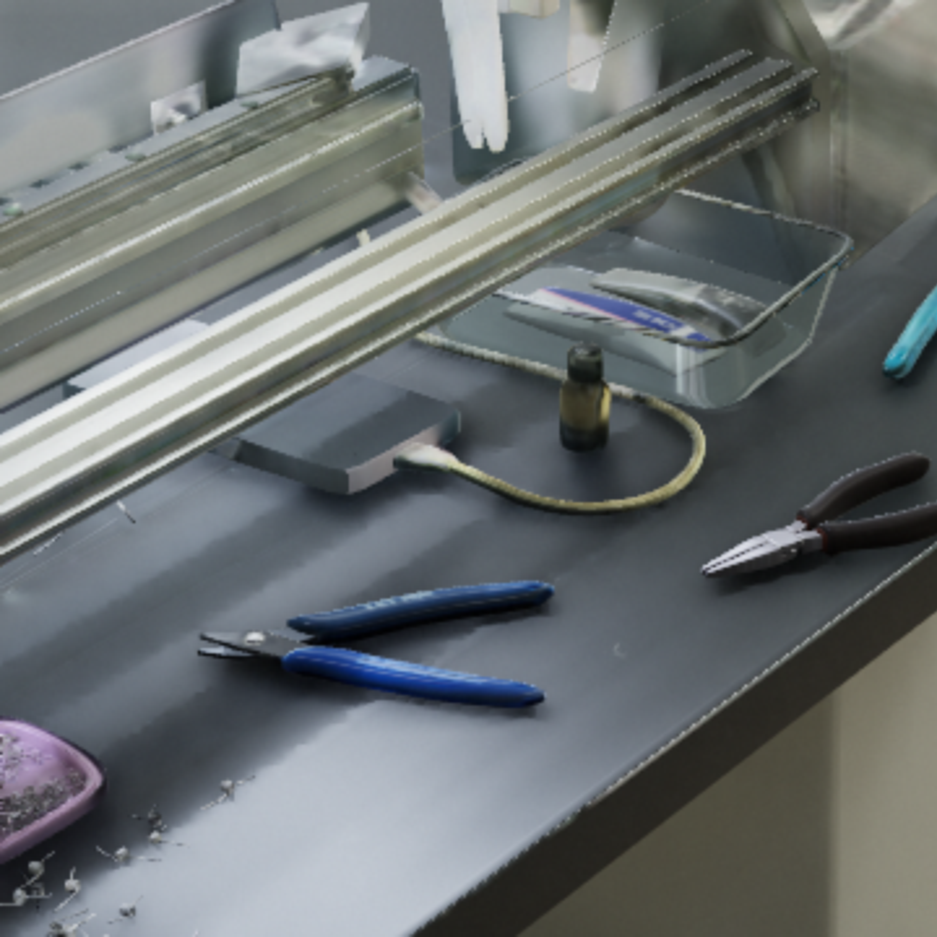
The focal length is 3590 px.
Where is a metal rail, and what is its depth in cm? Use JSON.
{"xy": [115, 232], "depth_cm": 132.8}
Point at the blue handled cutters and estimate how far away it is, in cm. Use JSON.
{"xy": [425, 680], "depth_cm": 126.9}
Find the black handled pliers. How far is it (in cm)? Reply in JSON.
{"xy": [922, 521], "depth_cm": 137.0}
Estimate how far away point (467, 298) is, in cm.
135.2
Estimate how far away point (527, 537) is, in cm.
137.8
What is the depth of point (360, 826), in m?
1.206
